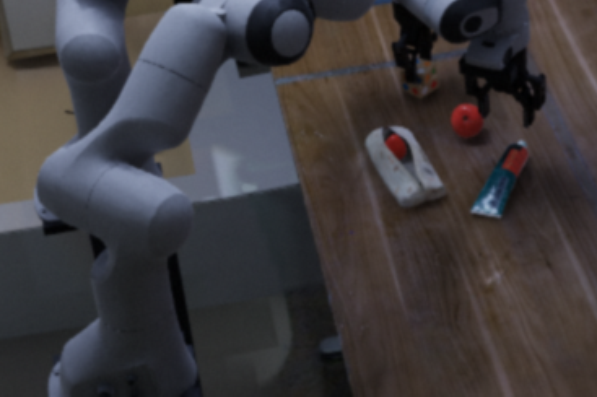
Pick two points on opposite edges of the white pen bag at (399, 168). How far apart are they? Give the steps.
Real size ≈ 8.5 cm
Edges: (382, 179), (424, 154)
Size in the image = √((424 − 382)² + (179 − 154)²) = 49 px
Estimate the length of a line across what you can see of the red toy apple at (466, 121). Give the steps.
Real size ≈ 5.9 cm
Edges: (466, 104), (466, 138)
Size in the image = 138 − 104 = 34 px
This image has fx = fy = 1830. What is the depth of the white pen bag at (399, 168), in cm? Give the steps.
Distance from the camera = focal length × real size / size in the image = 1830 × 8.5 / 49 = 317.4 cm
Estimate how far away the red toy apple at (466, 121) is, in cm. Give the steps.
Distance from the camera = focal length × real size / size in the image = 1830 × 5.9 / 34 = 317.6 cm
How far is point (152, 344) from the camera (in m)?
2.654
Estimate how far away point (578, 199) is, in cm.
303.5
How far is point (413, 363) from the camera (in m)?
2.743
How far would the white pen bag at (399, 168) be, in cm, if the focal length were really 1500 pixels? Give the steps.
Distance from the camera = focal length × real size / size in the image = 1500 × 8.5 / 49 = 260.2 cm
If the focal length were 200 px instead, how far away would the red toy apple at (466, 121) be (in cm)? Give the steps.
Distance from the camera = focal length × real size / size in the image = 200 × 5.9 / 34 = 34.7 cm
